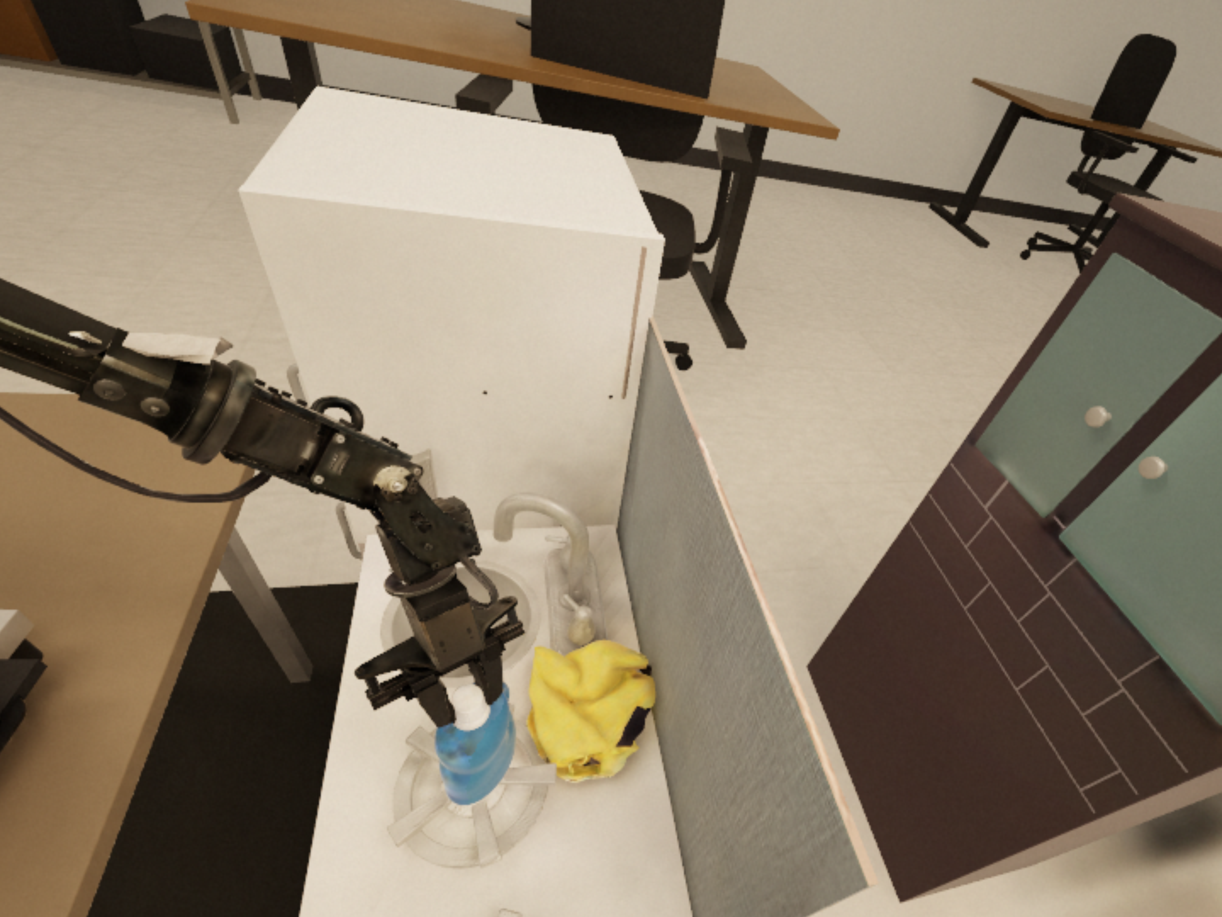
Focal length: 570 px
is the yellow cloth over 6 cm wide
Return a boolean. -> True
Please report the distance between the lens and the spout. -> Depth: 54.2 cm.
Looking at this photo, what's the depth of the blue detergent bottle @ x=474, y=753? -> 38.7 cm.
